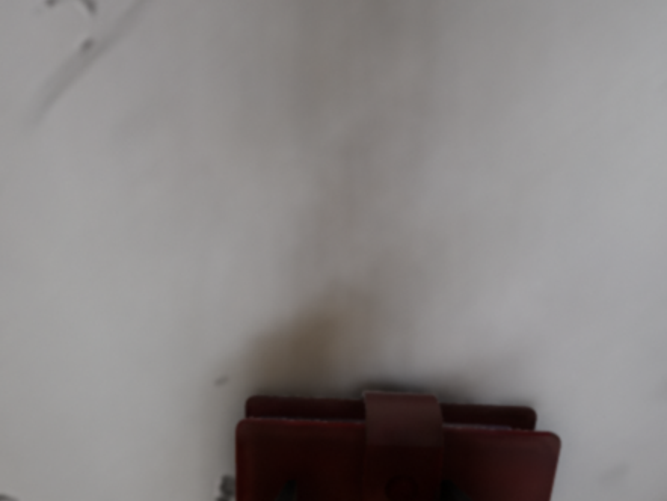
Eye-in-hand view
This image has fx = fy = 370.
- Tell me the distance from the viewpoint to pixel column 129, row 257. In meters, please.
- The camera is 0.124 m from pixel column 129, row 257.
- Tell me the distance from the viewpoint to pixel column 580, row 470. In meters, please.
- The camera is 0.145 m from pixel column 580, row 470.
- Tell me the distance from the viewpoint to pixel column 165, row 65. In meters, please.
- The camera is 0.111 m from pixel column 165, row 65.
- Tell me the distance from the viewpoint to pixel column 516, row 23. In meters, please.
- The camera is 0.110 m from pixel column 516, row 23.
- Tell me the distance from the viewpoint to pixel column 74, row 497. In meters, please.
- The camera is 0.146 m from pixel column 74, row 497.
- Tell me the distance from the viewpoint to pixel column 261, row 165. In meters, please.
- The camera is 0.118 m from pixel column 261, row 165.
